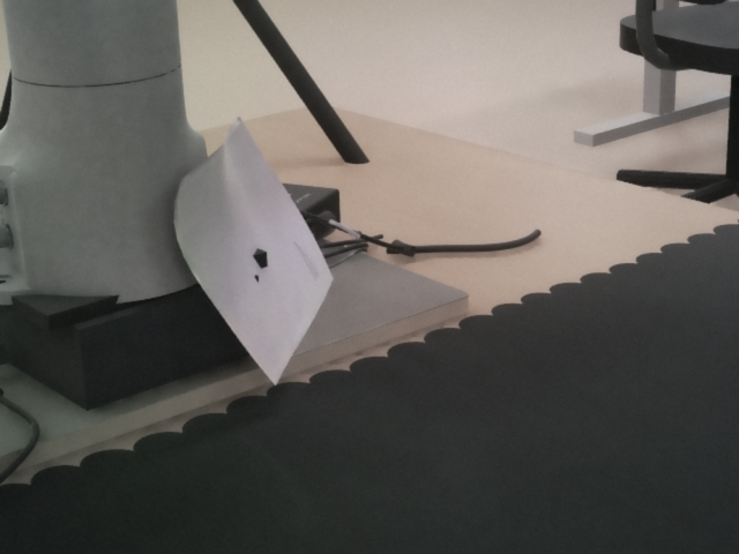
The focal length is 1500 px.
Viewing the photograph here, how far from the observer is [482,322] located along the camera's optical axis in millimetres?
1127

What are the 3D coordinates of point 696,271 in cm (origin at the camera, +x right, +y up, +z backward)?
(26.5, 0.4, -121.6)

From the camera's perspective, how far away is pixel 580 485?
0.885m

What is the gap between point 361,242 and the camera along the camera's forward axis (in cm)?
124.7

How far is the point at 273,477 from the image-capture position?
35.63 inches

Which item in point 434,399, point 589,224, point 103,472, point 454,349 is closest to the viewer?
point 103,472

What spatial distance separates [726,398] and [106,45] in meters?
0.460

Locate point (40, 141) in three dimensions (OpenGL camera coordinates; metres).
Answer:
(-0.209, 0.086, -0.957)

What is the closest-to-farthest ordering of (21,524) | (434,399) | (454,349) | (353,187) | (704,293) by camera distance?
1. (21,524)
2. (434,399)
3. (454,349)
4. (704,293)
5. (353,187)

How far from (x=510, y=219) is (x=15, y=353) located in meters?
0.505

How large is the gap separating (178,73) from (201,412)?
22.3cm

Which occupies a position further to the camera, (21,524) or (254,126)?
(254,126)

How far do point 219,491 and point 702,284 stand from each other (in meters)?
0.476

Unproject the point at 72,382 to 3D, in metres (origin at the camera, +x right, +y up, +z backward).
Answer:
(-0.192, -0.068, -0.971)

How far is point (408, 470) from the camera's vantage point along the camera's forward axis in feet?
2.980

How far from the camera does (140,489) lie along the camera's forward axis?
89.5 centimetres

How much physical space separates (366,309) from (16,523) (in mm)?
347

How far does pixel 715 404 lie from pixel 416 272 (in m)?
0.325

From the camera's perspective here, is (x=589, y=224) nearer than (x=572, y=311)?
No

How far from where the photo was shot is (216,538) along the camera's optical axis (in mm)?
839

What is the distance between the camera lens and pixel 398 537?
0.834 m

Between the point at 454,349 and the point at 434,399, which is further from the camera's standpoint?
the point at 454,349

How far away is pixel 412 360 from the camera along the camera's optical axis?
1.064 metres
